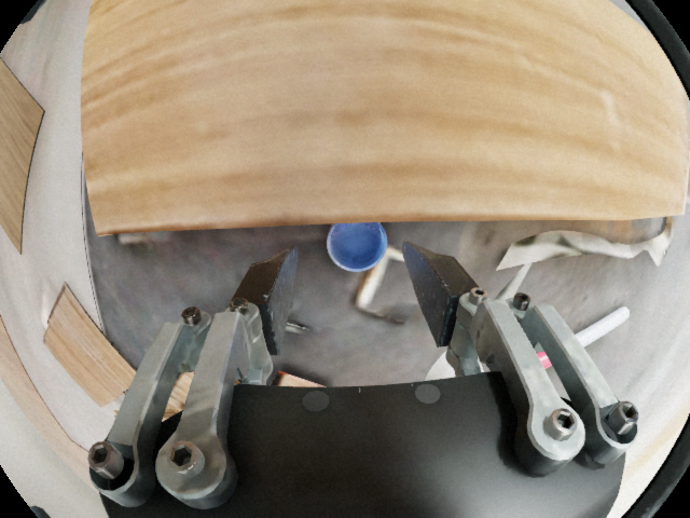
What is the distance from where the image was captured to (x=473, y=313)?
0.065 m

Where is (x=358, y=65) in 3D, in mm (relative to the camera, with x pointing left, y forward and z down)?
(-5, 91, -76)

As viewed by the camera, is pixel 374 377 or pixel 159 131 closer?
pixel 159 131

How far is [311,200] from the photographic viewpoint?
0.111 metres

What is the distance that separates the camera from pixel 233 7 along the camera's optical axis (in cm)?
7.7

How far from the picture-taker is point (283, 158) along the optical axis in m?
0.104

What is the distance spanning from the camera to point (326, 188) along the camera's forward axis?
109 mm

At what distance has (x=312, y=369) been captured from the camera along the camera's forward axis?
0.187 meters

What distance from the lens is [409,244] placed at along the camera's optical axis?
0.122 m

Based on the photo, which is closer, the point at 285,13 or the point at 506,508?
the point at 506,508

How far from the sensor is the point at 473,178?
10.8 centimetres

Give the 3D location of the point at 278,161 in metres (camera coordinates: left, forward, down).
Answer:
(0.027, 0.104, -0.039)

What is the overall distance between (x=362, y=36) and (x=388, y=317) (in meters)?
0.154

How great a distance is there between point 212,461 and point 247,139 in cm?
10.8

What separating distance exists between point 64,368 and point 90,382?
5.9 cm

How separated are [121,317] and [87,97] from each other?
0.166 m
